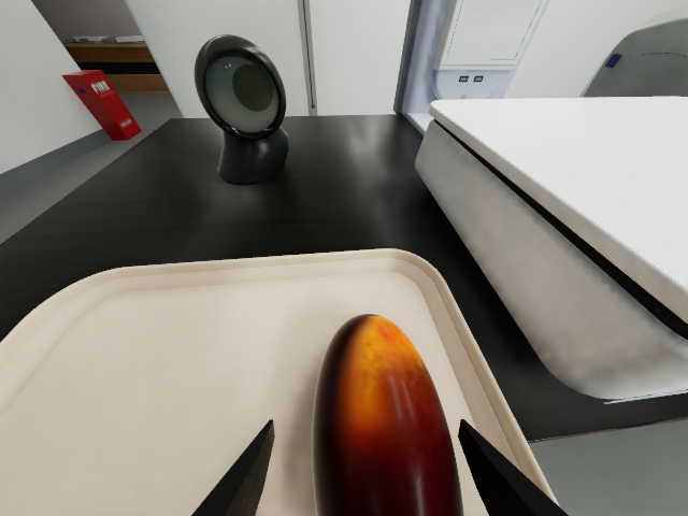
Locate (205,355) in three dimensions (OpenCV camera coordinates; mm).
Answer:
(-104, 73, 155)

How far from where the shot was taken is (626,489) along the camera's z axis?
731 mm

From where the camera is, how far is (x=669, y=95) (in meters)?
0.35

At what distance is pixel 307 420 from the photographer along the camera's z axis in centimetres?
13.1

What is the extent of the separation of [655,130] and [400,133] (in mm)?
352

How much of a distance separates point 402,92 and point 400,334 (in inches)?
24.27

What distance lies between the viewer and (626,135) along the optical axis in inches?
7.26

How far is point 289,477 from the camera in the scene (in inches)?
4.50

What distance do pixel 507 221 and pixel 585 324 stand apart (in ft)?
0.25

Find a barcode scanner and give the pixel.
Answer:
(252, 131)

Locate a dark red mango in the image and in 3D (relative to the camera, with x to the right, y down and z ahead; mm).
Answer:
(409, 468), at (24, 76, 74)

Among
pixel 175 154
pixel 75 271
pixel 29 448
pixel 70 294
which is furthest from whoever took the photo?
pixel 175 154

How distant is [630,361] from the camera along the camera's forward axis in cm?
9.7

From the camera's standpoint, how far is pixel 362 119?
0.52 meters

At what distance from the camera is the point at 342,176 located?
33.5 centimetres

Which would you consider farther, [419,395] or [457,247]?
[457,247]

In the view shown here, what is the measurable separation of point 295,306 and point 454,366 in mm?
133

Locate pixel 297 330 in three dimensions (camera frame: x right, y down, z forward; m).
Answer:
(-0.038, 0.059, 0.168)

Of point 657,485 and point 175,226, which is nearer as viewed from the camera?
point 175,226
